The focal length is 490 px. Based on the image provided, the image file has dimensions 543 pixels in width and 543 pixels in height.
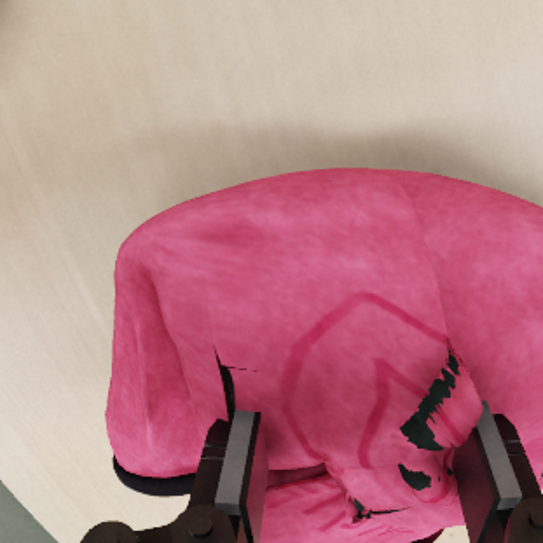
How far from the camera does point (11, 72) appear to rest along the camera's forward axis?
159 mm

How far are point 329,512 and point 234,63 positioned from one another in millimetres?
144

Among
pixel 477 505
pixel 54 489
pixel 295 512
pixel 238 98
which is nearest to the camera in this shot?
pixel 477 505

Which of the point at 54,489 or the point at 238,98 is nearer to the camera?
the point at 238,98

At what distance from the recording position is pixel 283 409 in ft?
0.373

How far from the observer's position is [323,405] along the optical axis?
0.111 meters

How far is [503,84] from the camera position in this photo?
14.2 cm

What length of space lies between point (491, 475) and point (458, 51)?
12.8 cm

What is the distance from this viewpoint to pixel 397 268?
0.109 meters

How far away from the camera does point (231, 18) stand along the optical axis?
0.145 meters

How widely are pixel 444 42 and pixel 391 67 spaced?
0.019m

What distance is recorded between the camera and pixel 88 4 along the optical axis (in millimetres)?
146

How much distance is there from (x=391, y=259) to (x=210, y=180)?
8.3 centimetres

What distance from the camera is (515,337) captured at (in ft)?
0.349

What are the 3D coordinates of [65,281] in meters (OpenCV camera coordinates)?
(-0.088, 0.003, 0.195)

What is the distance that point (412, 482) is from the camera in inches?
4.40

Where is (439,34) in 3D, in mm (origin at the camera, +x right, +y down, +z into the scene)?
(52, -78, 138)

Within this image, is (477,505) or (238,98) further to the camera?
(238,98)

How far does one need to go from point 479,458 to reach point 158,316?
0.092m

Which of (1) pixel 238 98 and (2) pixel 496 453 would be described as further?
(1) pixel 238 98

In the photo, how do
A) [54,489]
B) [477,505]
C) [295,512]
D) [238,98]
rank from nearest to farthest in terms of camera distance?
[477,505] < [295,512] < [238,98] < [54,489]

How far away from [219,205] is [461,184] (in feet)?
0.212

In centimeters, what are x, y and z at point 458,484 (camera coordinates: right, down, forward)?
(4.8, 5.5, 11.1)
